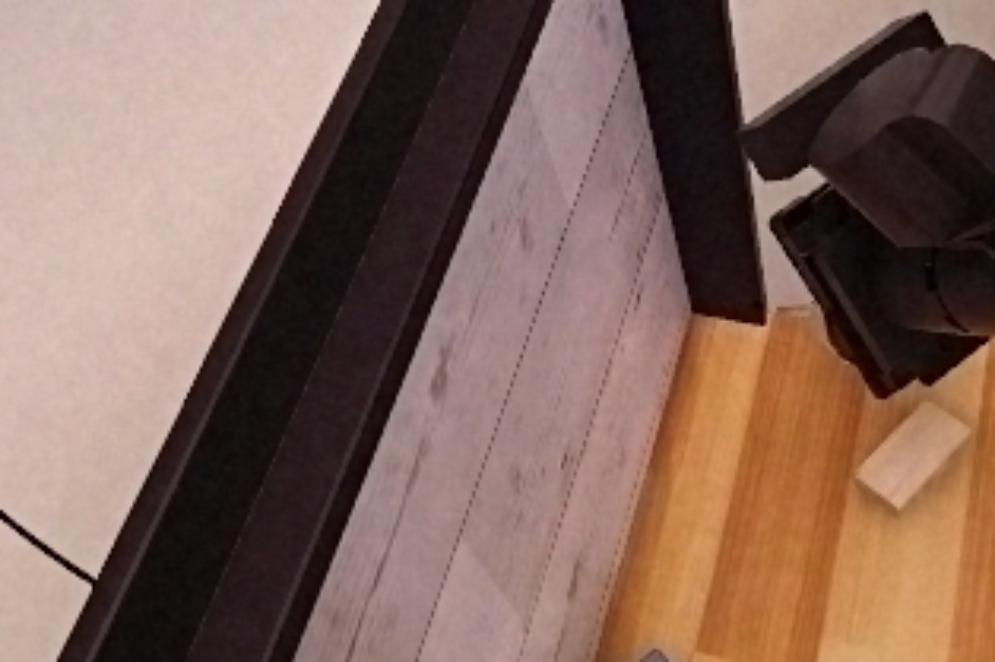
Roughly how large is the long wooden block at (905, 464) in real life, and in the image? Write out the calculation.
Real size ~ 6.2 cm
Edge pixels: (872, 500), (953, 414)
Apparent size = sqrt((953 - 872)**2 + (500 - 414)**2) = 118 px
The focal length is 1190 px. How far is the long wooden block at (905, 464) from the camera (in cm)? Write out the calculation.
Distance = focal length * real size / apparent size = 1190 * 6.2 / 118 = 62.5 cm
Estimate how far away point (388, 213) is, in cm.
32.9
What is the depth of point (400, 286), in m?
0.314
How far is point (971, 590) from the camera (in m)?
0.588
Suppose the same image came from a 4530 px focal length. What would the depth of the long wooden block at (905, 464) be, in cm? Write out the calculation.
Distance = focal length * real size / apparent size = 4530 * 6.2 / 118 = 238.0 cm
